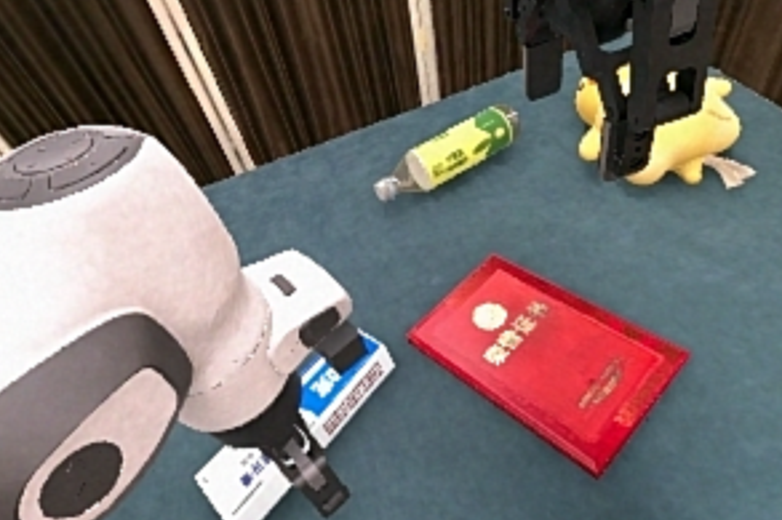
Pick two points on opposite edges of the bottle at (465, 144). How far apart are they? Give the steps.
Physical span ≈ 20.1 cm
Endpoints: (390, 186), (517, 117)
Span in the image = √((517 − 390)² + (186 − 117)²) = 145 px
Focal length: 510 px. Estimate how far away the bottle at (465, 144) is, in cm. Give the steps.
Depth = focal length × physical span ÷ span in the image = 510 × 20.1 ÷ 145 = 70.7 cm
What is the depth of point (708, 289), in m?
0.52
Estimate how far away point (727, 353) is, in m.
0.47
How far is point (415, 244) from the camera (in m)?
0.67
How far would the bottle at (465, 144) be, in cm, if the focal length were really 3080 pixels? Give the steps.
Depth = focal length × physical span ÷ span in the image = 3080 × 20.1 ÷ 145 = 427.0 cm
